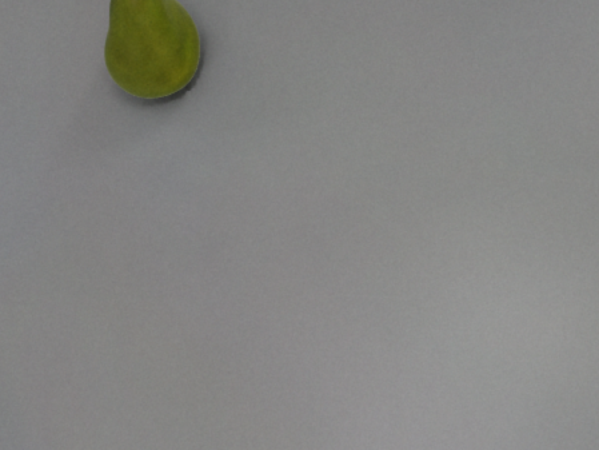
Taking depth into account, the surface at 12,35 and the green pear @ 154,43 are 6.6 inches apart.
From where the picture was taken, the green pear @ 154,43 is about 18.7 inches away.
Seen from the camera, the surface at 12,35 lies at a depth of 22.2 inches.
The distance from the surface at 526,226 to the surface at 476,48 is 5.4 inches.
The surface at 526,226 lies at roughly 18.9 inches from the camera.
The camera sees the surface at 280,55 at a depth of 20.9 inches.
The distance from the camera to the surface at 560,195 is 19.0 inches.
